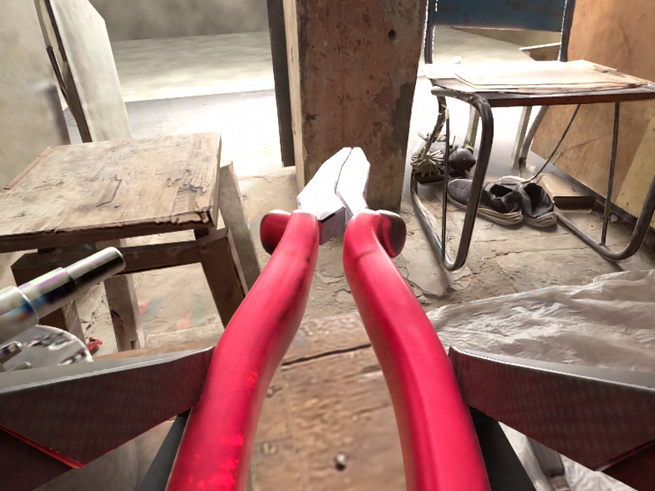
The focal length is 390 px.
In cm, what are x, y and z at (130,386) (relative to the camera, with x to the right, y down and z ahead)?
(-2.4, 1.7, 4.8)

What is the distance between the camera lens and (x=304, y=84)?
1.010m

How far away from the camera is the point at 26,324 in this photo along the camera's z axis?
14.2 cm

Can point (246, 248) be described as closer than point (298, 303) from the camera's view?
No

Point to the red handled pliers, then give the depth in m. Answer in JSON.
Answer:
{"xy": [443, 454], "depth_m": 0.062}

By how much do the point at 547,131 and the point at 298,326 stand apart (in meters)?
1.521

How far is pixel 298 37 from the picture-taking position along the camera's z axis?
3.096 feet

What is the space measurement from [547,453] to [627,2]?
1.119 metres

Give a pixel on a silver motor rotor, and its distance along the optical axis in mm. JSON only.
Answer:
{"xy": [49, 291], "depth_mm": 148}

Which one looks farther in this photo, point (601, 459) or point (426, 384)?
point (426, 384)

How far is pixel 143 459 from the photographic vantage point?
0.608 ft

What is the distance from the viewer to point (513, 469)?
0.067m

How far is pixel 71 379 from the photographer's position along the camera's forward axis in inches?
1.50

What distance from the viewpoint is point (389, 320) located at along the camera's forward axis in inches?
3.50

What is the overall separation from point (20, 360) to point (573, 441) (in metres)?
0.192

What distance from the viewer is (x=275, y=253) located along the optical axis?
0.111 m

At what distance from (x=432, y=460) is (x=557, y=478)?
26.99 inches

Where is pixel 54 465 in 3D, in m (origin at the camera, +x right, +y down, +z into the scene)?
(-0.026, 0.021, 0.038)

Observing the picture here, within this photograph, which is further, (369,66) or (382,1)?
(369,66)
